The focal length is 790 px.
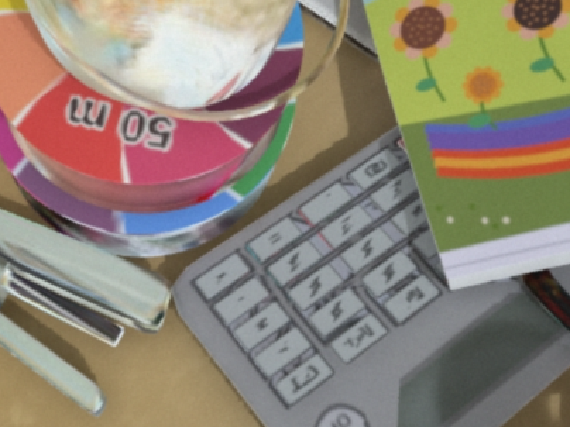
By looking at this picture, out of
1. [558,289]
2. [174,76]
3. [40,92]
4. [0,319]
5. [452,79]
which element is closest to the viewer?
[174,76]

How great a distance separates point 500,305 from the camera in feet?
1.059

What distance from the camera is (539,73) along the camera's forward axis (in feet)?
1.083

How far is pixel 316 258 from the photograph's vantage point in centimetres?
32.6

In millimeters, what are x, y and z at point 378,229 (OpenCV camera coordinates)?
(38, 6, 333)

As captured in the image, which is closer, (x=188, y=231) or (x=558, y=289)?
(x=558, y=289)

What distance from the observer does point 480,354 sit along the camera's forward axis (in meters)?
0.314

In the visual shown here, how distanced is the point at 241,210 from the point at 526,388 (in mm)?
138

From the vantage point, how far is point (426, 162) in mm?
327

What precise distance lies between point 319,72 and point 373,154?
0.079 m

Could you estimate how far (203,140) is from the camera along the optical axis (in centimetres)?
27.9

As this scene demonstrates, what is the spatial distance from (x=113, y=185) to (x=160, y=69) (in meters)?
0.062

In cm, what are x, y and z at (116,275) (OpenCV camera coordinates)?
(-6.7, 2.5, 31.0)

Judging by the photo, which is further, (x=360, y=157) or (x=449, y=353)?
(x=360, y=157)

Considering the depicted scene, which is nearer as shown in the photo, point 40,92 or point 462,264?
point 40,92

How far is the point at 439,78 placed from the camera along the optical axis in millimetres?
339

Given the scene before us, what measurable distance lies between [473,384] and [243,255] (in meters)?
0.102

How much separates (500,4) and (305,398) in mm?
183

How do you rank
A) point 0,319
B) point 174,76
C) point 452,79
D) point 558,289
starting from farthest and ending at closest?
point 452,79 > point 558,289 > point 0,319 > point 174,76

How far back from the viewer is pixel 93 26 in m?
0.221

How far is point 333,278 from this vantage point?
0.323 metres

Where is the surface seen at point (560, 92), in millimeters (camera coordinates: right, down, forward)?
(107, -48, 325)

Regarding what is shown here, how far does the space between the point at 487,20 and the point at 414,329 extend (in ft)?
0.438
